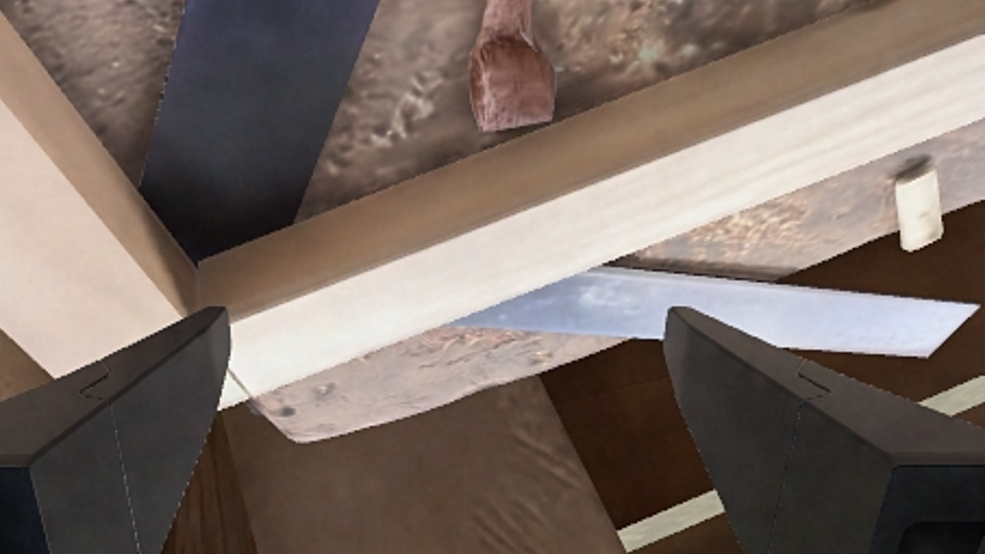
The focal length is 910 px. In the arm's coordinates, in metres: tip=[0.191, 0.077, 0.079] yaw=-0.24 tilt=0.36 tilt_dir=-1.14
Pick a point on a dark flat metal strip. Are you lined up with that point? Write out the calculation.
Dark flat metal strip: pixel (233, 177)
Going straight down, the gripper lands at: (356, 30)
Offset right in the image ≈ -0.041 m
Offset up in the image ≈ -0.047 m
Image right, in the arm's axes = (cos(yaw), sin(yaw)) = (cos(-0.24), sin(-0.24)) = (0.971, -0.238)
Image up, in the arm's axes = (-sin(yaw), cos(yaw)) = (0.238, 0.971)
Move = offset right × image right + offset up × image up = -0.041 × (0.971, -0.238) + (-0.047) × (0.238, 0.971) = (-0.051, -0.036) m
New position = tip + move = (0.191, 0.077) + (-0.051, -0.036) = (0.140, 0.041) m
Distance to move = √((-0.051)² + (-0.036)²) = 0.062 m
Lined up (within 0.02 m)? 0.062 ≥ 0.02, so no
